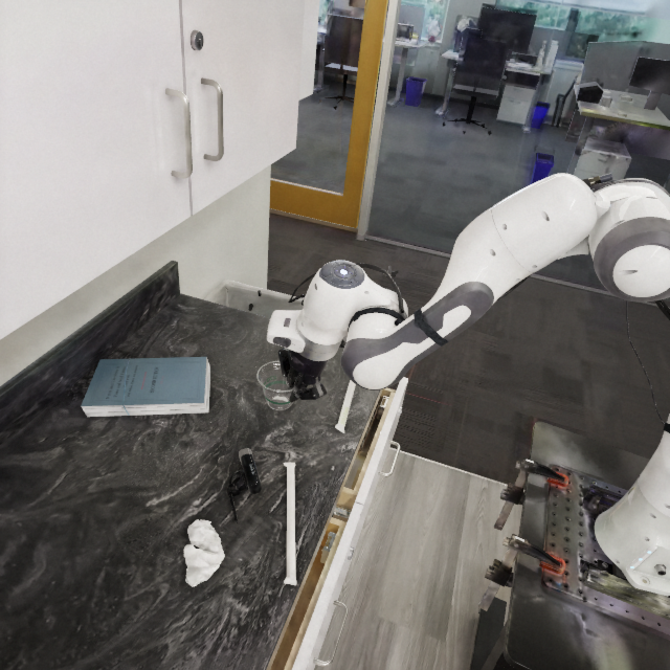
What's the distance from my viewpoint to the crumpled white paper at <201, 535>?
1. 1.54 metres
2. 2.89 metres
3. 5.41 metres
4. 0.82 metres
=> 4
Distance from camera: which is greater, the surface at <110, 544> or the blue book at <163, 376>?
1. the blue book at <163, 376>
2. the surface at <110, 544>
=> 1
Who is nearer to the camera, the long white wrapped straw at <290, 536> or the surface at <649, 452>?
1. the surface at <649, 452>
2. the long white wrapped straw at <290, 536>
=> 2
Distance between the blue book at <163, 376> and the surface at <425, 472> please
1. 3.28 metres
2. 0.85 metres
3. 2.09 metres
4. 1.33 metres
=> 4
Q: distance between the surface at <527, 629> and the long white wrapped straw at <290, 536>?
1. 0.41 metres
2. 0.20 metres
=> 1
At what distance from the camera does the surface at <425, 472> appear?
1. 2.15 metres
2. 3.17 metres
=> 1
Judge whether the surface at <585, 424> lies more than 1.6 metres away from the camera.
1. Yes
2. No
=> 1
